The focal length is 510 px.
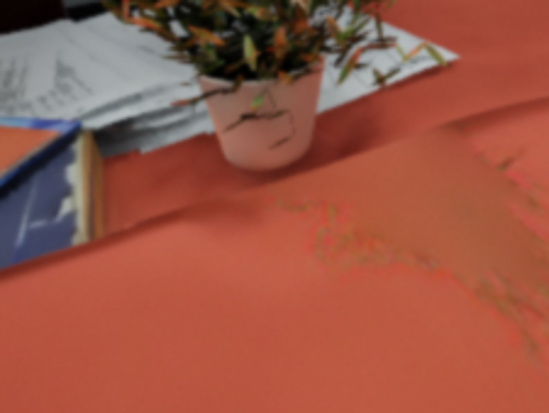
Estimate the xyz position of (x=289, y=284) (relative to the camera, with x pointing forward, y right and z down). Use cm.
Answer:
(27.9, 0.9, 4.0)

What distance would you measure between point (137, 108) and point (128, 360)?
0.320m

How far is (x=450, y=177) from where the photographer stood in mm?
319

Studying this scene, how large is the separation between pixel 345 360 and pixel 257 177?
0.738 feet

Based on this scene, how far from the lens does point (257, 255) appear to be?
11.48 inches

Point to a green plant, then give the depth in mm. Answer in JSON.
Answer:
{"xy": [257, 133], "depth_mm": 415}

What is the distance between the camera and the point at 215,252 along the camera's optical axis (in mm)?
295

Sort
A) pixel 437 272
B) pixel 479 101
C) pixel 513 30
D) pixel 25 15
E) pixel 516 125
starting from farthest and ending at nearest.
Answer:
pixel 25 15 → pixel 513 30 → pixel 479 101 → pixel 516 125 → pixel 437 272

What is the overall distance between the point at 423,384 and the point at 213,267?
4.78 inches

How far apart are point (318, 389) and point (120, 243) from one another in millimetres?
138

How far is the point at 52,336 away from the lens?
10.66 inches

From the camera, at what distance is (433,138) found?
0.348 meters

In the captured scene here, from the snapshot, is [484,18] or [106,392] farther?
[484,18]

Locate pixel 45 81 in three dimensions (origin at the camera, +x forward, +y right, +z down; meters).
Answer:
(0.614, -0.269, -0.150)

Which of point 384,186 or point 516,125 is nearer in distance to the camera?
point 384,186

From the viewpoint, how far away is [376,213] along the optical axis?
0.303m

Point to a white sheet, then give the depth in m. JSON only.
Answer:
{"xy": [140, 103], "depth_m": 0.539}

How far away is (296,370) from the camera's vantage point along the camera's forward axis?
25.2cm

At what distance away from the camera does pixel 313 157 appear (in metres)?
0.462
